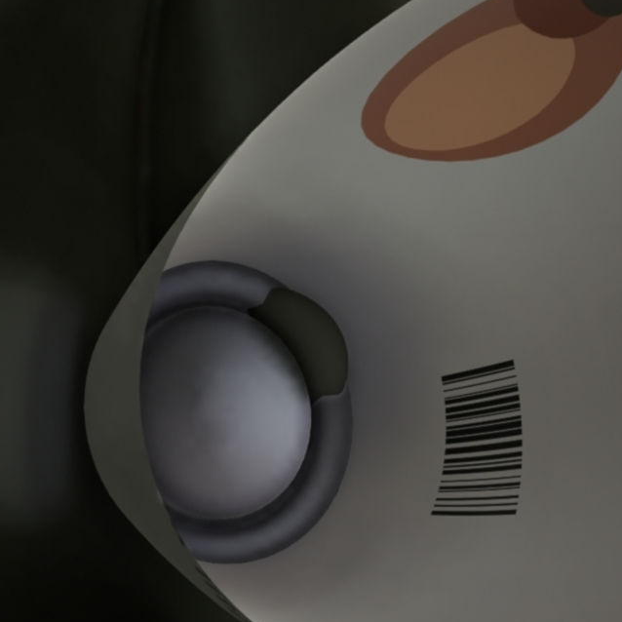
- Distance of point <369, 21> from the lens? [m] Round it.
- 0.06 m.
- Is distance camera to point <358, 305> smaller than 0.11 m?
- Yes.
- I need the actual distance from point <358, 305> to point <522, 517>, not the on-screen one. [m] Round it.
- 0.05 m.
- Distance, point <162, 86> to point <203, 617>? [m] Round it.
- 0.15 m.
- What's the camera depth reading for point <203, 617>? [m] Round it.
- 0.07 m.
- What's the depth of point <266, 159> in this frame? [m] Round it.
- 0.03 m.
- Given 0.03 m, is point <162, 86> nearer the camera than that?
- No.
